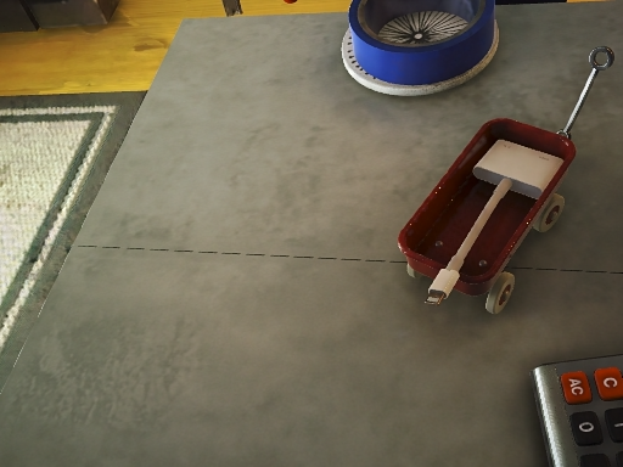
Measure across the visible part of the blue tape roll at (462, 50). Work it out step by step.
True span ≈ 8.8 cm
Edges: (352, 42), (492, 42)
Span in the image = 492 − 352 = 140 px
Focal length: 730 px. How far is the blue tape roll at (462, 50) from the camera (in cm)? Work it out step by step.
Depth = focal length × true span / span in the image = 730 × 8.8 / 140 = 45.9 cm
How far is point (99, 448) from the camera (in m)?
0.352
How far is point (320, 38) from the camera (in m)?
0.520
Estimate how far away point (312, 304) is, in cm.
37.9
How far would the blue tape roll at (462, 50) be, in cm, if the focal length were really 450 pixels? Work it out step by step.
Depth = focal length × true span / span in the image = 450 × 8.8 / 140 = 28.3 cm
